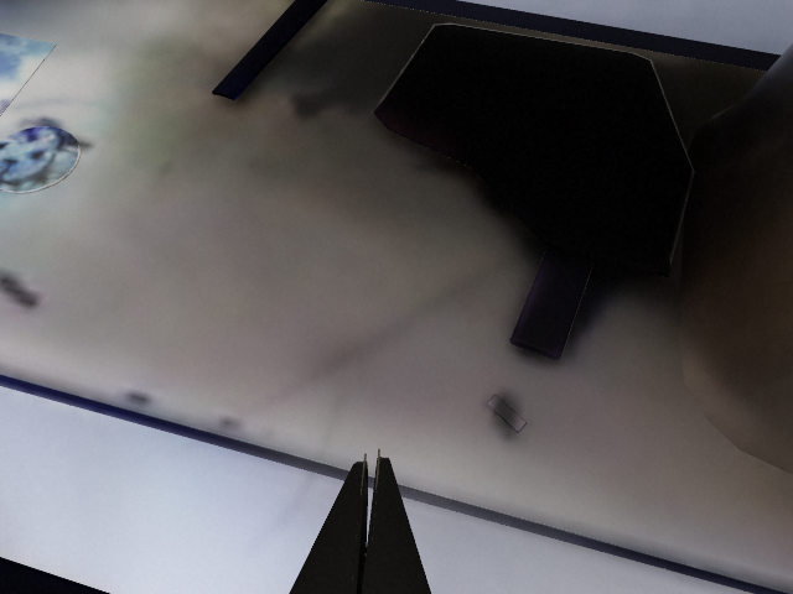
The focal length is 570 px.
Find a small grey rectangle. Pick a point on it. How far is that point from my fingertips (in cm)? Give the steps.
Where the fingertips would meet: pixel (369, 455), depth ≈ 7.9 cm
Small grey rectangle: pixel (509, 416), depth ≈ 14.7 cm
Forward = object depth − fingertip depth = 14.7 − 7.9 = 6.8 cm
Right of the fingertips ≈ 3.3 cm
Down from the fingertips ≈ 0.9 cm
Straight-line distance = √(forward² + right² + down²) = √(6.8² + 3.3² + 0.9²) = 7.6 cm
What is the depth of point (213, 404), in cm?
15.2
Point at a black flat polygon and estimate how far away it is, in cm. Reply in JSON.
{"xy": [530, 134], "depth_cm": 18.5}
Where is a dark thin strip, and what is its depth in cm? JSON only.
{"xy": [300, 17], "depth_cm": 21.7}
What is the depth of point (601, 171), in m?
0.176
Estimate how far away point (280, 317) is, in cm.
16.3
